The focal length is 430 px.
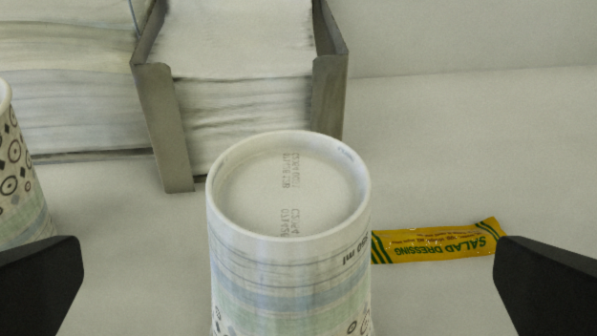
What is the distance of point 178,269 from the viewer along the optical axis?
0.283 metres

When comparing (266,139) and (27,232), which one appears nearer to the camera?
(266,139)

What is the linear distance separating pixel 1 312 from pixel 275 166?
0.378 feet

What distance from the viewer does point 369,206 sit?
0.150 meters

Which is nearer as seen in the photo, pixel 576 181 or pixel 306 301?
pixel 306 301

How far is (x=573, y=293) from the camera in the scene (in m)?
0.066

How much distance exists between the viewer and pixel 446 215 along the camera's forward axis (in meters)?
0.319

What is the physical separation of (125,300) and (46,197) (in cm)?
12.9

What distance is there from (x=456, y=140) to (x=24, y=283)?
0.372 m

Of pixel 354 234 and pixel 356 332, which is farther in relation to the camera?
pixel 356 332

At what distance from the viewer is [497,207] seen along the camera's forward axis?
1.067 feet

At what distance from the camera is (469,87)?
18.19 inches

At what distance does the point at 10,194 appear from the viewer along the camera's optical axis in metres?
0.243

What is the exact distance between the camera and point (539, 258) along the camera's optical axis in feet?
0.242

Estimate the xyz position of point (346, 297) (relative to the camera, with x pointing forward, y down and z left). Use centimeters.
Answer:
(16.0, 4.8, -1.8)

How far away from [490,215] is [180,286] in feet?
0.743

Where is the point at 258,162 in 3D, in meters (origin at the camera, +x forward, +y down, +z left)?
(0.175, -0.002, 0.016)
